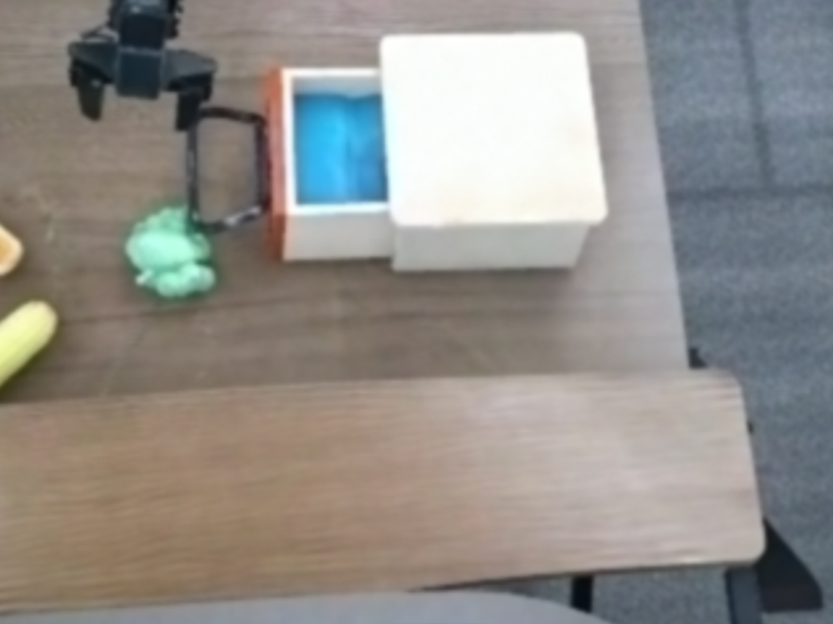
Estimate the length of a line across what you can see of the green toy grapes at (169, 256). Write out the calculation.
True span ≈ 6.3 cm
Edges: (156, 215), (183, 296)
Apparent span = √((183 - 156)² + (296 - 215)²) = 85 px
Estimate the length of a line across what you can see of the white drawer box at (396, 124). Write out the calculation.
True span ≈ 17.2 cm
Edges: (396, 37), (396, 269)
Apparent span = 269 - 37 = 232 px
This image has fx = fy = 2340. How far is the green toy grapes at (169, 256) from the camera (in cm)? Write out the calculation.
Depth = focal length × true span / apparent span = 2340 × 6.3 / 85 = 173.4 cm
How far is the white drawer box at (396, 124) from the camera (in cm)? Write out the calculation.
Depth = focal length × true span / apparent span = 2340 × 17.2 / 232 = 173.5 cm
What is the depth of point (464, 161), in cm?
167.8
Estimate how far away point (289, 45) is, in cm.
182.4
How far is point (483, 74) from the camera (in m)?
1.711
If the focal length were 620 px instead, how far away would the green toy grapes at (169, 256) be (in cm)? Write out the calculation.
Depth = focal length × true span / apparent span = 620 × 6.3 / 85 = 46.0 cm
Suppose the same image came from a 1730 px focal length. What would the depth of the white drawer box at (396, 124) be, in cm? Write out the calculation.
Depth = focal length × true span / apparent span = 1730 × 17.2 / 232 = 128.3 cm
